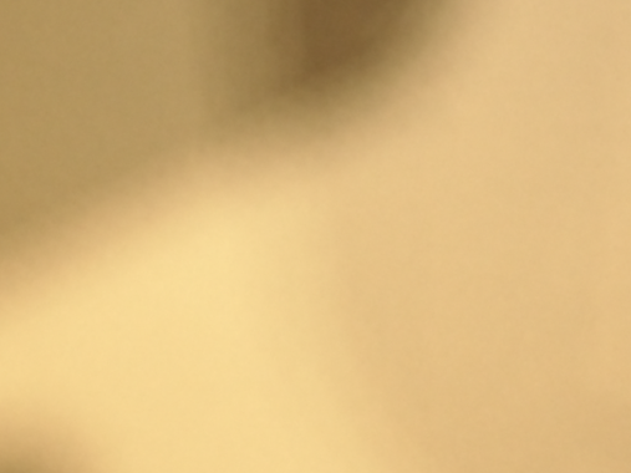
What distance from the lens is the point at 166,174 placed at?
0.292 ft

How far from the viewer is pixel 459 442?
3.87 inches

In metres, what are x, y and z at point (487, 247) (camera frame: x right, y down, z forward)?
(0.013, 0.001, 0.093)

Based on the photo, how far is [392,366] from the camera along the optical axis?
9.6 cm

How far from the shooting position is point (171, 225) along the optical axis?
90mm

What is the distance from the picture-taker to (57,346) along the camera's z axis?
93 millimetres

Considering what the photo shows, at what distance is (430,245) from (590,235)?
12mm

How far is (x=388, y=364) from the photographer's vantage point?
0.096 metres

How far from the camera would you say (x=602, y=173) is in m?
0.092

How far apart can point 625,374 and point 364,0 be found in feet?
0.120

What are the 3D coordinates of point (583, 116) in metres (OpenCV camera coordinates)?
(0.019, -0.009, 0.091)

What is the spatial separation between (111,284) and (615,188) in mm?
38

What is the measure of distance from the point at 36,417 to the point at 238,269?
0.80 inches

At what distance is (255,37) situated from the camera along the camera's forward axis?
86 millimetres

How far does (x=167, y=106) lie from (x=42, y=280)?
0.054 feet

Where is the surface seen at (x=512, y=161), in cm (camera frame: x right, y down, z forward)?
(1.4, -0.6, 9.1)

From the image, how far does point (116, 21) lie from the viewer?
0.085 m

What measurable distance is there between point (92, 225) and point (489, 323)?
0.104ft
